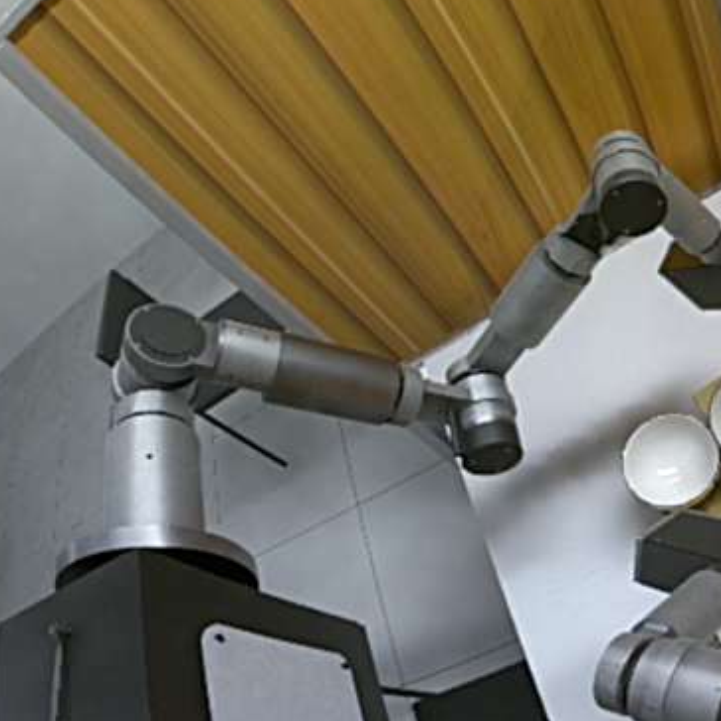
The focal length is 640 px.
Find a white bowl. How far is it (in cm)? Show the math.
Position in the image: (682, 444)
Opposite edges: (671, 414), (671, 509)
Size in pixels = 509 - 414 = 95 px
Real size ≈ 11.2 cm
Depth = focal length * real size / size in pixels = 640 * 11.2 / 95 = 75.5 cm
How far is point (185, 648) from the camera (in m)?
0.301
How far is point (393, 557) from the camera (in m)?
1.824
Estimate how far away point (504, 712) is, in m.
1.145
